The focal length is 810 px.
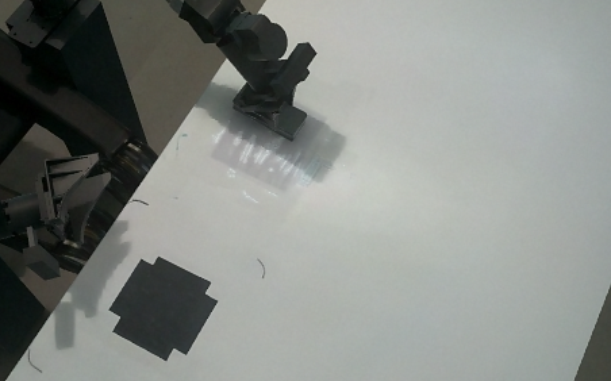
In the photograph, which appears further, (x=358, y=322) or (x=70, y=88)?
(x=70, y=88)

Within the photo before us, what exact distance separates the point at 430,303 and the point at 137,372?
48.1 centimetres

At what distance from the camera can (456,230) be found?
1.375m

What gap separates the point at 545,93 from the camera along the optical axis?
1499 millimetres

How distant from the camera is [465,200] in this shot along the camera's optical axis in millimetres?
1401

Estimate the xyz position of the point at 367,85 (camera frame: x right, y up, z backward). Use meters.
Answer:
(0.113, 0.193, -1.503)

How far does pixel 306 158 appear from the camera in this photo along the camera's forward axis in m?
1.434

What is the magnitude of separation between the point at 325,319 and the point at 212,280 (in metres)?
0.195

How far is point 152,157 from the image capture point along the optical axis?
169.1 centimetres

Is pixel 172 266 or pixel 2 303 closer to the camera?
pixel 172 266

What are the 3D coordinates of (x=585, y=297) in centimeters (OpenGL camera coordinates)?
(45.4, -17.4, -132.5)

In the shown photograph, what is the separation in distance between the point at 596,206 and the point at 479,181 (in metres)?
0.201

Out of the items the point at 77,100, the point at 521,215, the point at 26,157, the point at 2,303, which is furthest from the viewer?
the point at 26,157

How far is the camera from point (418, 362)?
127.3 centimetres

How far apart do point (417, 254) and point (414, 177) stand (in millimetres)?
145

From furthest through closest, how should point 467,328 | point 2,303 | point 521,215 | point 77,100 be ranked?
point 2,303, point 77,100, point 521,215, point 467,328

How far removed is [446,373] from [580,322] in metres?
0.235

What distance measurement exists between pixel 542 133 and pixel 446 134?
6.74 inches

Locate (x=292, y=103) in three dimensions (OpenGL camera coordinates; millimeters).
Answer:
(-23, 155, -1440)

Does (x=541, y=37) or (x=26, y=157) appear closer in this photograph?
(x=541, y=37)

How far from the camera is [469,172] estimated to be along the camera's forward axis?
1425 millimetres

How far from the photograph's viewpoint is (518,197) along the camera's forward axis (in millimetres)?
1404

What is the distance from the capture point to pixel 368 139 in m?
1.452
